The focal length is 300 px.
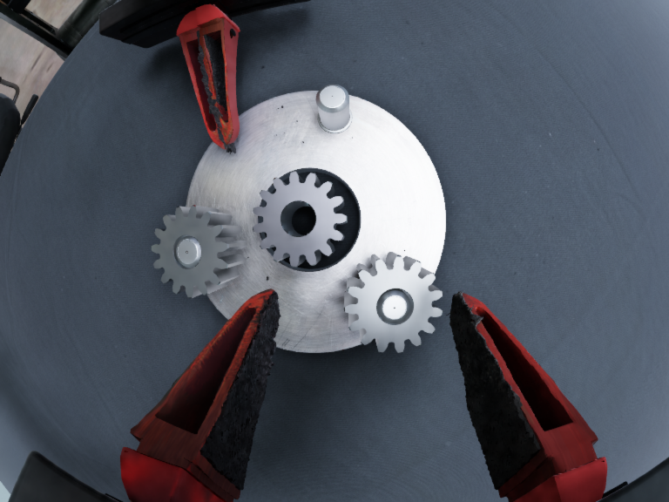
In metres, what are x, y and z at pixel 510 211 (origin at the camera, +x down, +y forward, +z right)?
(-0.022, 0.148, 0.099)

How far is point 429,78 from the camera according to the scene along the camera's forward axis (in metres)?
0.145

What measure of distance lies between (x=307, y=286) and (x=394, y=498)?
17.4cm

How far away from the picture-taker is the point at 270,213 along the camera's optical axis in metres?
0.129

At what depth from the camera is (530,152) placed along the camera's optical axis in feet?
0.475

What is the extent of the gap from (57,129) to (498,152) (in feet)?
1.067

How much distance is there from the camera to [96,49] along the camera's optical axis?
5.99 inches

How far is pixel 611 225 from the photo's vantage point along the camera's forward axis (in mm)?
144

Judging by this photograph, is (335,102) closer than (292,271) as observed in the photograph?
Yes

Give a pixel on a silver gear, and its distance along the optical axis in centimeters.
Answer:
(361, 302), 12.1 centimeters

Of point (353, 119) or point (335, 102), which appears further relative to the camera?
point (353, 119)

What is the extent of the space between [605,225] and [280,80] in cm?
22.9

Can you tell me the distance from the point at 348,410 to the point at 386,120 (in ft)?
0.532

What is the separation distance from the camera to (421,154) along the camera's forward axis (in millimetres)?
141

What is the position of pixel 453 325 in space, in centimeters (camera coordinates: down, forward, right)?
(2.4, 8.9, 3.8)

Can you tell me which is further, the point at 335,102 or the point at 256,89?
the point at 256,89

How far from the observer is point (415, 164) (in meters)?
0.141

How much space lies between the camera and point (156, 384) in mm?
165
